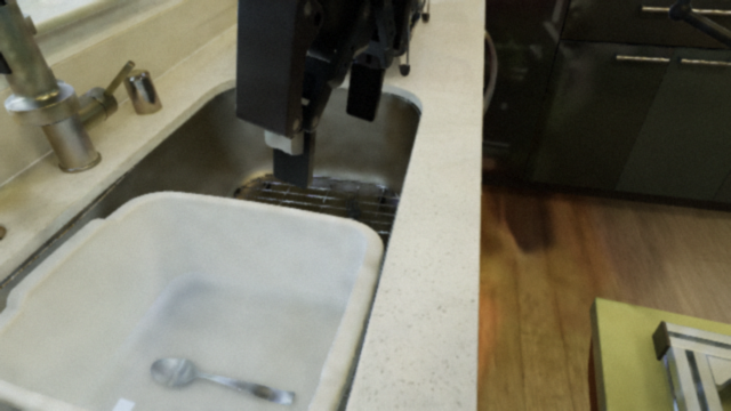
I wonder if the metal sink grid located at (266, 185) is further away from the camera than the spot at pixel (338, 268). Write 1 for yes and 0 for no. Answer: 1
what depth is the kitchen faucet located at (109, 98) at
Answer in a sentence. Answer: Seen from the camera, the kitchen faucet located at (109, 98) lies at a depth of 63.7 centimeters.
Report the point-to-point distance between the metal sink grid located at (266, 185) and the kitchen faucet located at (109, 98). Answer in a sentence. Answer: In the real scene, the metal sink grid located at (266, 185) and the kitchen faucet located at (109, 98) are separated by 36.4 centimeters, point to point.
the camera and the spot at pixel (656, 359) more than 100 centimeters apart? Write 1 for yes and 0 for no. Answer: 0
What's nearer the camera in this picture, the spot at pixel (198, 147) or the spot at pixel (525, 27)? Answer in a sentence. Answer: Of the spot at pixel (198, 147) and the spot at pixel (525, 27), the lower depth value goes to the spot at pixel (198, 147).
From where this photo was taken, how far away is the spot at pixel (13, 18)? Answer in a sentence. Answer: The spot at pixel (13, 18) lies at roughly 32.7 centimeters from the camera.
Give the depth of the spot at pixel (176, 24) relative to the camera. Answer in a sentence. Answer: In this image, the depth of the spot at pixel (176, 24) is roughly 88.6 centimeters.
